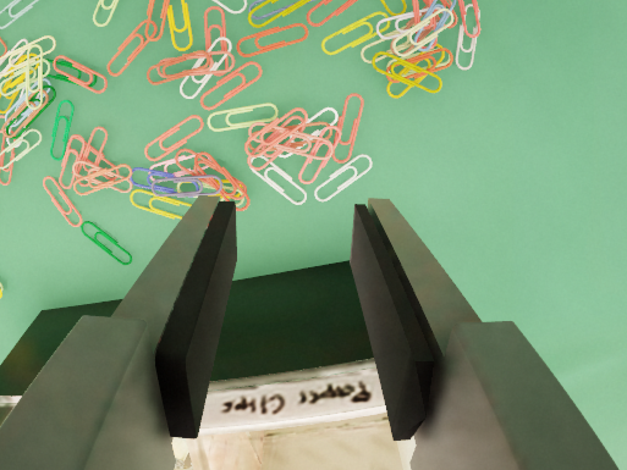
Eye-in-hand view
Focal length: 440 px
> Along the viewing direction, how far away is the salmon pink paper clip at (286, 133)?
16.0cm
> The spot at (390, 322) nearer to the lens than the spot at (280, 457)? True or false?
True
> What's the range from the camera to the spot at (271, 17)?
14.7cm
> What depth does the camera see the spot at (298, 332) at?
14.9cm
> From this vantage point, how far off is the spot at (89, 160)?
16.6cm
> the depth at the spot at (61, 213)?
17.4cm
